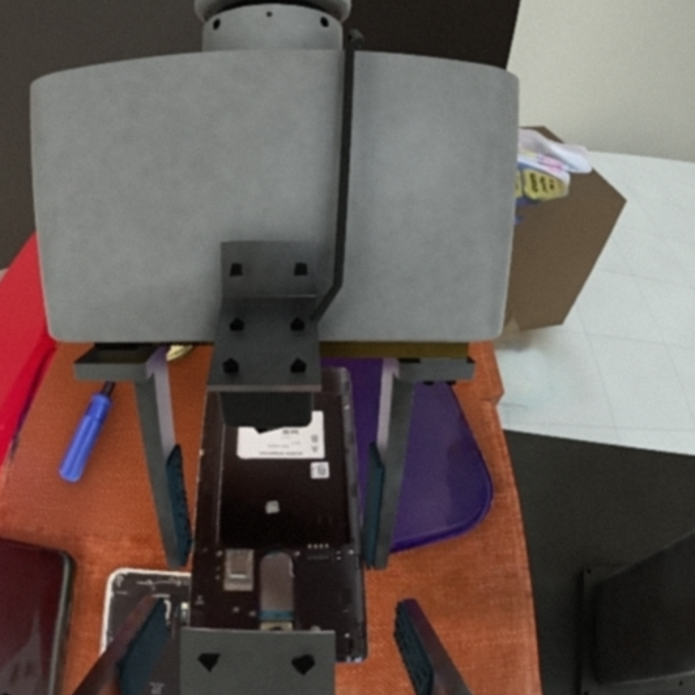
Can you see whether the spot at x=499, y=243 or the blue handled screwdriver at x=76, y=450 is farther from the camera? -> blue handled screwdriver at x=76, y=450
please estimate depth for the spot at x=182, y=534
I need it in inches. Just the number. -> 7.0
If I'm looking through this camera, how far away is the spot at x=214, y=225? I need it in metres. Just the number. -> 0.131
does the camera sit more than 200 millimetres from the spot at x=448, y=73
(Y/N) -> N
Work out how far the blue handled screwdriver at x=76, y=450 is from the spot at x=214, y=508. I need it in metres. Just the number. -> 0.140
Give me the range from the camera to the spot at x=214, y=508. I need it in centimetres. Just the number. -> 20.6
